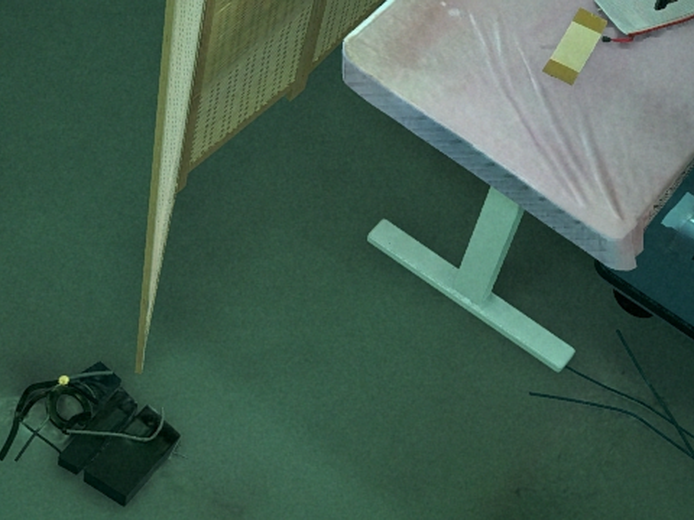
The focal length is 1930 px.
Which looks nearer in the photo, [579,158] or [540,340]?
[579,158]

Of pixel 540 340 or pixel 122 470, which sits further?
pixel 540 340

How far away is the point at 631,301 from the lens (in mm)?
4595

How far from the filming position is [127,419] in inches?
166.54

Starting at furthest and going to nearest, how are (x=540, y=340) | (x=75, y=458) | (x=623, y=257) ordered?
(x=540, y=340)
(x=75, y=458)
(x=623, y=257)

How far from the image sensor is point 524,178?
3.871 metres

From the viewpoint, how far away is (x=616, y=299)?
15.170 feet

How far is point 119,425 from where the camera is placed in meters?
4.198

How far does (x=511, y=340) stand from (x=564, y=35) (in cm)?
78.8

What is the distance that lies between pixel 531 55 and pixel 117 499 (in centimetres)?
128.2

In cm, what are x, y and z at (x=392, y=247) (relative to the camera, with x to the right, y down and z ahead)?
(10.8, -2.9, 459.2)

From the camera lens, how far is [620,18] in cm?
415.3

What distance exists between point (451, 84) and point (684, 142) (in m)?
0.493

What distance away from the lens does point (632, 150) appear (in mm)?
3959

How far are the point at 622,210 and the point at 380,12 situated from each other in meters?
0.665

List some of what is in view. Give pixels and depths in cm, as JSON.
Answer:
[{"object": "black rectangular box", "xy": [125, 405], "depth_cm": 422.2}, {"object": "black case", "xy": [143, 458], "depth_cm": 413.8}]

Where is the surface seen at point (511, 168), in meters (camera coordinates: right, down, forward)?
(0.328, -0.184, 3.880)

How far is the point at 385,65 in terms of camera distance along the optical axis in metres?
3.979
